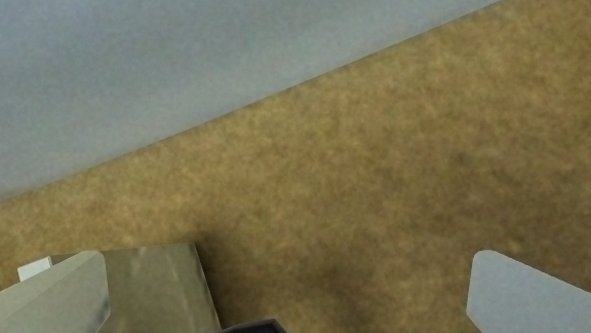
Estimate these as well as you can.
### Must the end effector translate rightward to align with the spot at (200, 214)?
no

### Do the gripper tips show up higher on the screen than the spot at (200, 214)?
No.

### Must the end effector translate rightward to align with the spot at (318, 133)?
yes

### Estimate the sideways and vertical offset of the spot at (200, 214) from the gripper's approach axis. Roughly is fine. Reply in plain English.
In the gripper's frame, pointing the fingers straight at the spot at (200, 214) calls for a shift of 7 centimeters to the left and 5 centimeters down.

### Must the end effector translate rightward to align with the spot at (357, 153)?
yes

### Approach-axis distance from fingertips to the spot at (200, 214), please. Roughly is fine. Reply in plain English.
The remaining forward travel before the fingers are even with the spot at (200, 214) is 24 centimeters.

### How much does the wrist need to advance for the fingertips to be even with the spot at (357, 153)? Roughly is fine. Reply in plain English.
The along-axis distance from the fingertips to the spot at (357, 153) works out to 24 centimeters.

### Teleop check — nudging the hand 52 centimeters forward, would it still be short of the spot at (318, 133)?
no

